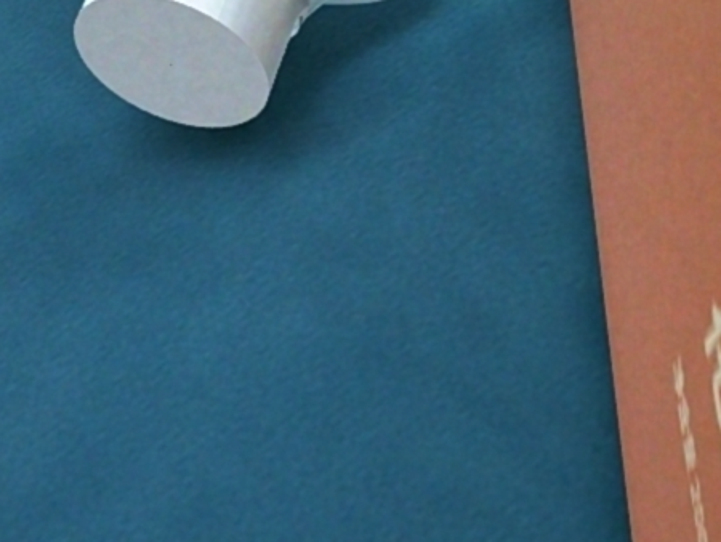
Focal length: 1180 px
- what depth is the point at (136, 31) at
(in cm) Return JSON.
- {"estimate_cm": 16.6}
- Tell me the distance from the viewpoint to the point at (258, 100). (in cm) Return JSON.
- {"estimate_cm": 17.3}
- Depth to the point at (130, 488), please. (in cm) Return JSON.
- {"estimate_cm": 16.8}
